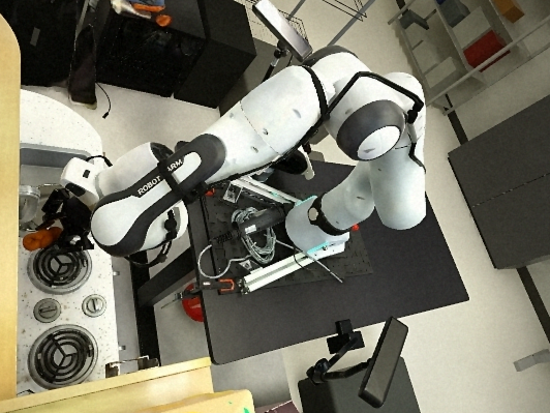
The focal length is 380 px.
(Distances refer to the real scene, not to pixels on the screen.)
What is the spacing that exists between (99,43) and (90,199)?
1237 millimetres

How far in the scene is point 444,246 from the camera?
5.472ft

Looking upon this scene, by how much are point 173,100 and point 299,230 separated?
4.392ft

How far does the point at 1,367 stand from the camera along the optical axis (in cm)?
41.9

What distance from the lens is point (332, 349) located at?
1.109m

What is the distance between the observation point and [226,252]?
986 mm

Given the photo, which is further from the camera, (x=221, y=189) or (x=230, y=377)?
(x=230, y=377)

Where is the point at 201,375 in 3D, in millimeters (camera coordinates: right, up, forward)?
(-102, -234, 524)

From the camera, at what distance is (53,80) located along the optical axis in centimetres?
161.1

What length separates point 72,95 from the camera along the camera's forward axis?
1.677m

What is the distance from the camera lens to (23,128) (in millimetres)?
965

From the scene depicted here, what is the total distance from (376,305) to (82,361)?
871 mm

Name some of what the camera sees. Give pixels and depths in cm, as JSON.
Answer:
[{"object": "grey cable", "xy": [270, 239], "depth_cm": 106.6}]

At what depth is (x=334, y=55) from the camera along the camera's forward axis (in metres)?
0.616

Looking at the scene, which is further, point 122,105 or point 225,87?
point 225,87

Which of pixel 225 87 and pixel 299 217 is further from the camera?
pixel 225 87

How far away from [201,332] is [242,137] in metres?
1.253

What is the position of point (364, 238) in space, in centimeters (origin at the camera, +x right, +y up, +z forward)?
(32.1, -11.5, 136.6)
